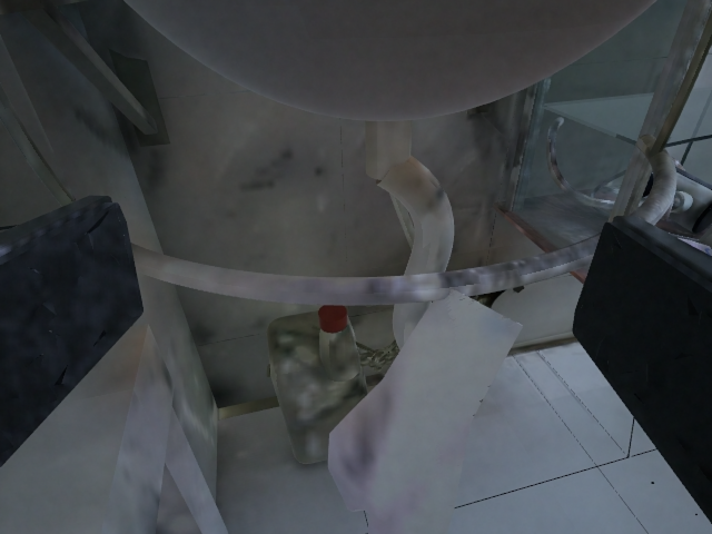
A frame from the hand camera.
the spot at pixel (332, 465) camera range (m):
0.419
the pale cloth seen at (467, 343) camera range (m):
0.240
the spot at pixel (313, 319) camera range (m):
0.749
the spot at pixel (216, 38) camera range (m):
0.202
